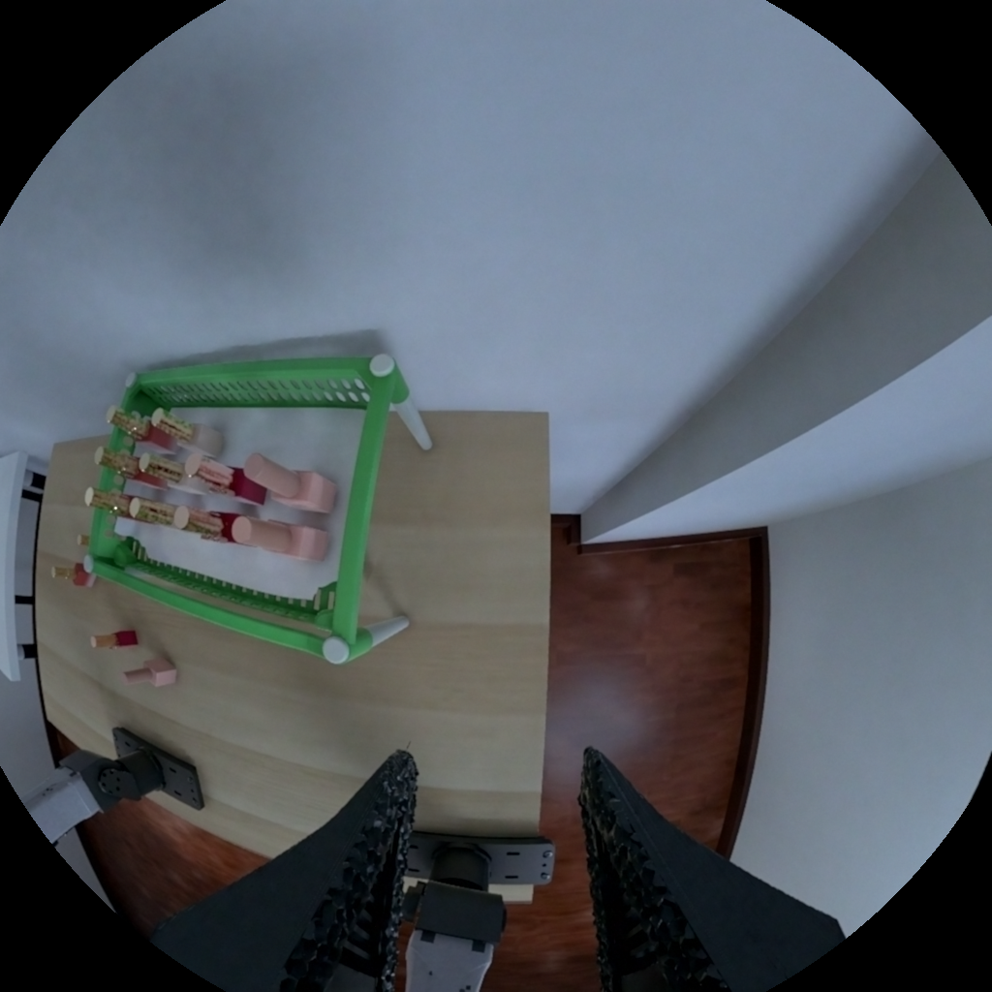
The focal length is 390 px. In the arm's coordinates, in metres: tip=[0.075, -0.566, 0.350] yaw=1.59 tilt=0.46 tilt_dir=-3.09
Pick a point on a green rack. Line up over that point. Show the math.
Green rack: at (339, 619)
Going straight down, the gripper lands at: (501, 628)
Offset right in the image ≈ -0.096 m
Offset up in the image ≈ 0.024 m
Image right, in the arm's axes = (cos(yaw), sin(yaw)) = (cos(1.59), sin(1.59)) = (-0.019, 1.000)
Image up, in the arm's axes = (-sin(yaw), cos(yaw)) = (-1.000, -0.019)
Move = offset right * image right + offset up * image up = -0.096 * (-0.019, 1.000) + 0.024 * (-1.000, -0.019) = (-0.022, -0.096) m
Goal = tip + move = (0.075, -0.566) + (-0.022, -0.096) = (0.053, -0.662) m
Length of the move = sqrt((-0.022)^2 + (-0.096)^2) = 0.098 m
Lined up already (within 0.02 m)? 0.098 >= 0.02, so no
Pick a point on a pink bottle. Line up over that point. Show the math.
Pink bottle: at (308, 538)
Going straight down, the gripper lands at: (501, 628)
Offset right in the image ≈ -0.126 m
Offset up in the image ≈ 0.073 m
Image right, in the arm's axes = (cos(yaw), sin(yaw)) = (cos(1.59), sin(1.59)) = (-0.019, 1.000)
Image up, in the arm's axes = (-sin(yaw), cos(yaw)) = (-1.000, -0.019)
Move = offset right * image right + offset up * image up = -0.126 * (-0.019, 1.000) + 0.073 * (-1.000, -0.019) = (-0.071, -0.127) m
Goal = tip + move = (0.075, -0.566) + (-0.071, -0.127) = (0.004, -0.693) m
Length of the move = sqrt((-0.071)^2 + (-0.127)^2) = 0.145 m
Lined up already (within 0.02 m)? 0.145 >= 0.02, so no
